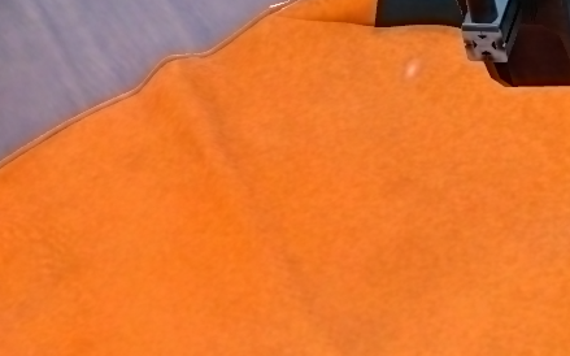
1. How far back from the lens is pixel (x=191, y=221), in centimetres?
67.5 centimetres.
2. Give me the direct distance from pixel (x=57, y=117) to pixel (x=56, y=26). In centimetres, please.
They're about 4.6 centimetres apart.
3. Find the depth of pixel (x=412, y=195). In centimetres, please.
65.7 centimetres, roughly.
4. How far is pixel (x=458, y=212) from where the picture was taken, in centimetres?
64.8 centimetres or so.
